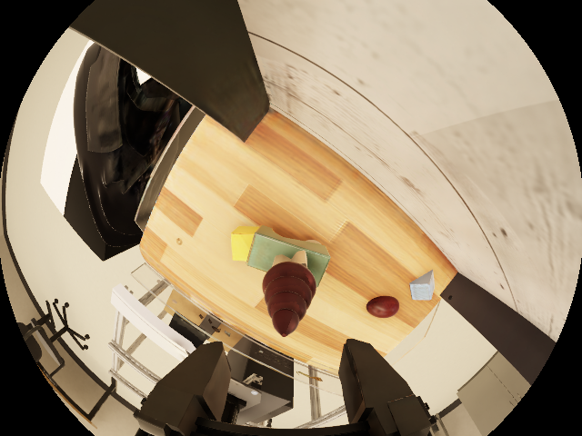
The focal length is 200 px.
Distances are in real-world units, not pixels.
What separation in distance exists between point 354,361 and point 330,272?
15.8cm

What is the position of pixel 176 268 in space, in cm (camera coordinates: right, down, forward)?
(-14.3, 6.3, 22.1)

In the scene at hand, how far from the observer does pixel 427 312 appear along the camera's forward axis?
229 millimetres

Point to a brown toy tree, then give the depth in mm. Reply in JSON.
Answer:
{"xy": [286, 306], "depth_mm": 92}

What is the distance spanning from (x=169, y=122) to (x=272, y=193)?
0.271 metres

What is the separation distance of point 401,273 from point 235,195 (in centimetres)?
21.4

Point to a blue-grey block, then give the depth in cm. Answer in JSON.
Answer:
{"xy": [416, 290], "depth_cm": 21.3}

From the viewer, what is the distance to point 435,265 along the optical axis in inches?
8.46

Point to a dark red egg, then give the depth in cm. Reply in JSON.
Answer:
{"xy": [379, 310], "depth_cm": 21.1}

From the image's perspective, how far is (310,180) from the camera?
0.199 metres

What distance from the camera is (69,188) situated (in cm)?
25.6

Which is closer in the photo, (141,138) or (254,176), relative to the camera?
(254,176)

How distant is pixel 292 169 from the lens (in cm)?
19.8

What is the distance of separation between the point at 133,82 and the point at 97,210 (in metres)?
0.225

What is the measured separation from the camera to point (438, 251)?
8.31 inches

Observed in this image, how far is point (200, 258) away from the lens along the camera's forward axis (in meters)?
0.217

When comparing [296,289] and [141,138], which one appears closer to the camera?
[296,289]

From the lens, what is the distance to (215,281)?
0.222 metres

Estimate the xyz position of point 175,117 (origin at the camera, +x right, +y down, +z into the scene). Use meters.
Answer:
(-0.223, -0.193, 0.311)

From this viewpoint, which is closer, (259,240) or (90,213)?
(259,240)

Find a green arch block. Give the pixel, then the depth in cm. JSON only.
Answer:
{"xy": [270, 244], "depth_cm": 15.2}
